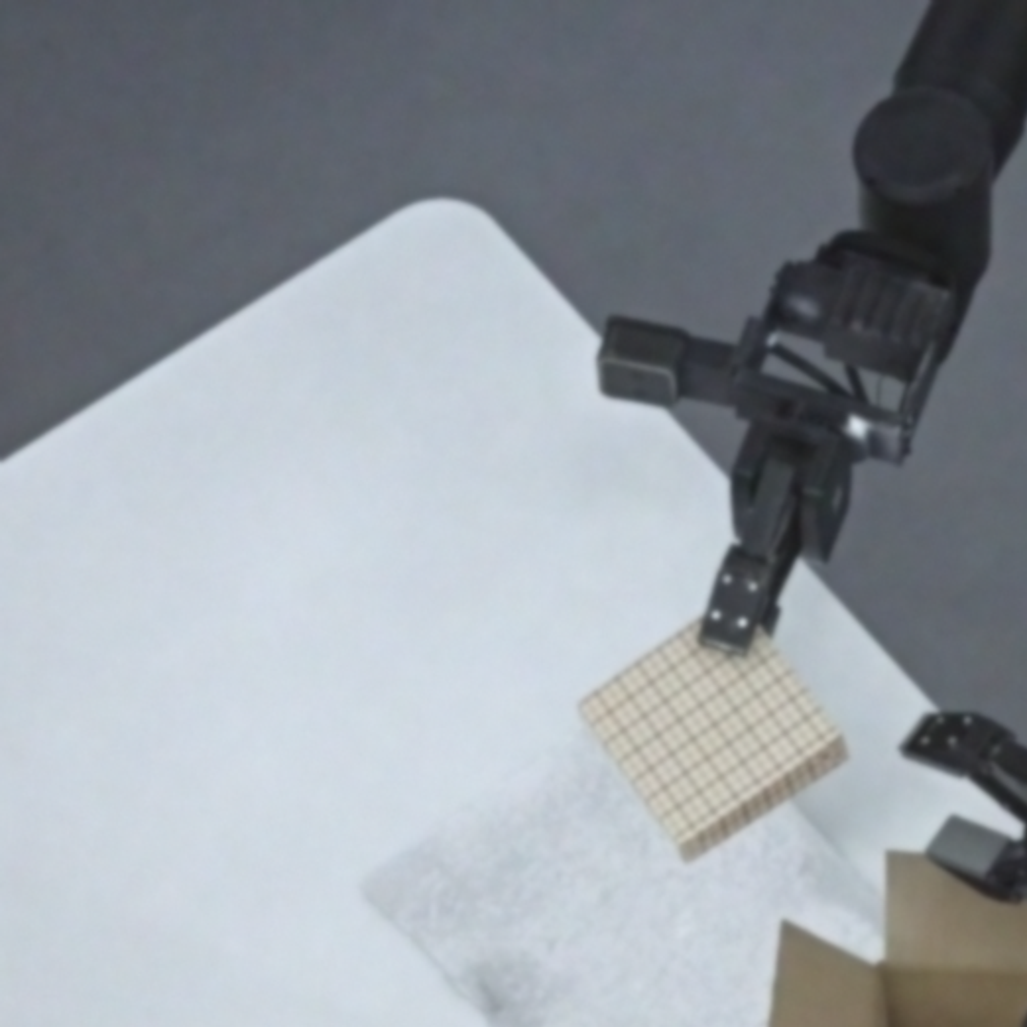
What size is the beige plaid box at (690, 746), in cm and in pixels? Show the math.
Physical size ≈ 10.7 cm
Edges: (629, 789), (795, 673)
Apparent size = √((795 − 629)² + (789 − 673)²) = 203 px
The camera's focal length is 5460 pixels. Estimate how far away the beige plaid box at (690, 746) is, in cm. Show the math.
Distance from the camera = focal length × physical size / apparent size = 5460 × 10.7 / 203 = 287.8 cm
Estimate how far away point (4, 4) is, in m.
4.437
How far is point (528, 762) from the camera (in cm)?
311.5
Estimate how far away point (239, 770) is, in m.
3.126
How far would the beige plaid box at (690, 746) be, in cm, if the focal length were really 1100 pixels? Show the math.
Distance from the camera = focal length × physical size / apparent size = 1100 × 10.7 / 203 = 58.0 cm
